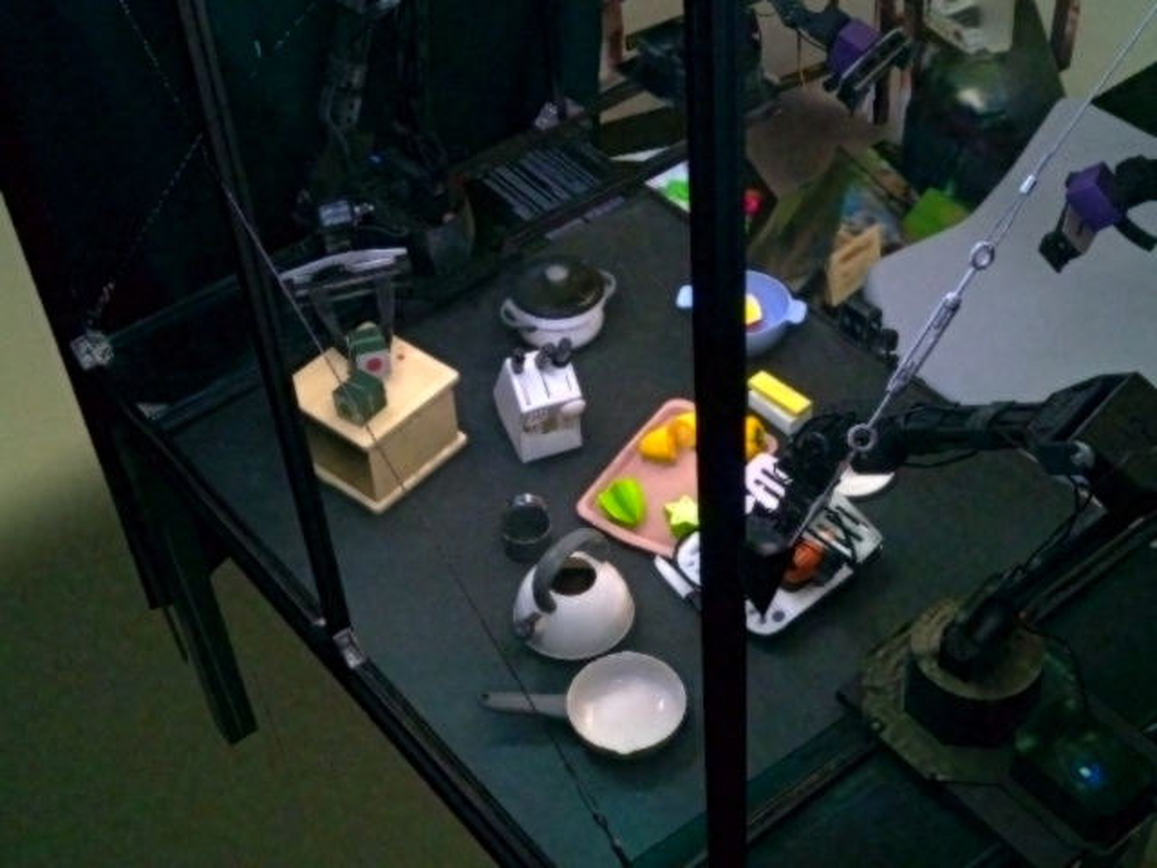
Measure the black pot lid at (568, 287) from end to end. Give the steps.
Physical span: about 11.9 cm
Edges: (508, 287), (605, 287)
Apparent span = 605 - 508 = 97 px
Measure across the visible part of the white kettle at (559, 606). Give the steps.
Physical span: about 13.1 cm
Edges: (511, 627), (623, 579)
Apparent span = sqrt((623 - 511)^2 + (627 - 579)^2) = 122 px
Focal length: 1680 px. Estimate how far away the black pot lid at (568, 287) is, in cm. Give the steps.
Depth = focal length * physical span / apparent span = 1680 * 11.9 / 97 = 206.1 cm
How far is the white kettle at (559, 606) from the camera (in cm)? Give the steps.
Depth = focal length * physical span / apparent span = 1680 * 13.1 / 122 = 180.4 cm
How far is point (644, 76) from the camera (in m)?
2.438
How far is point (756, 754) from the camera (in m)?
1.636
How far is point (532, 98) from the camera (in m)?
2.392
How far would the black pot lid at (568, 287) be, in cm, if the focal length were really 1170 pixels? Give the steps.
Depth = focal length * physical span / apparent span = 1170 * 11.9 / 97 = 143.5 cm
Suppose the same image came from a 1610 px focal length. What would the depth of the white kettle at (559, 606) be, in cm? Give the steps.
Depth = focal length * physical span / apparent span = 1610 * 13.1 / 122 = 172.9 cm
